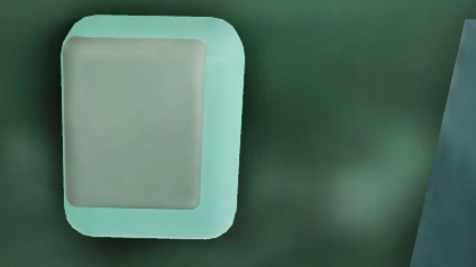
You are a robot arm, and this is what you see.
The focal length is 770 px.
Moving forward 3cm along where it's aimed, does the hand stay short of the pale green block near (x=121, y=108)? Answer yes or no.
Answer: no
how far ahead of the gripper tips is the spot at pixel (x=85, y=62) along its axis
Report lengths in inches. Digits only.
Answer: 0.6
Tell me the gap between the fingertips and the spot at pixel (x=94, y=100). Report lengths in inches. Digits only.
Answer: 0.6
